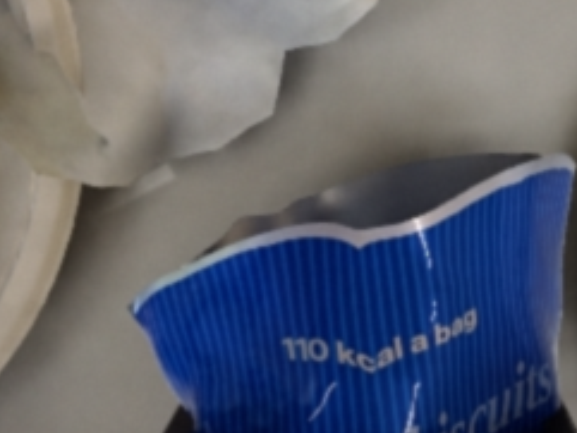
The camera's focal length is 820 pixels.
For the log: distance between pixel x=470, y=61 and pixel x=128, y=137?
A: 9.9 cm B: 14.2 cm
A: 9.9 cm
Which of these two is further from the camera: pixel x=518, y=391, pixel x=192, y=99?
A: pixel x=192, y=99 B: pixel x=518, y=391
A: pixel x=192, y=99
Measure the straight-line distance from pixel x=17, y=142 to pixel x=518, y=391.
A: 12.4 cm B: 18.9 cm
A: 12.4 cm
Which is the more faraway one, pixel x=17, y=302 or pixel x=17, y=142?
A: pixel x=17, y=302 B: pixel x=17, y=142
A: pixel x=17, y=302
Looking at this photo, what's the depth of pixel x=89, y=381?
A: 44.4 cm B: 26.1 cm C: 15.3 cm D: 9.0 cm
B: 26.1 cm
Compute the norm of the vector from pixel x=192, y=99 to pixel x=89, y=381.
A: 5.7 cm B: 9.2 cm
B: 9.2 cm
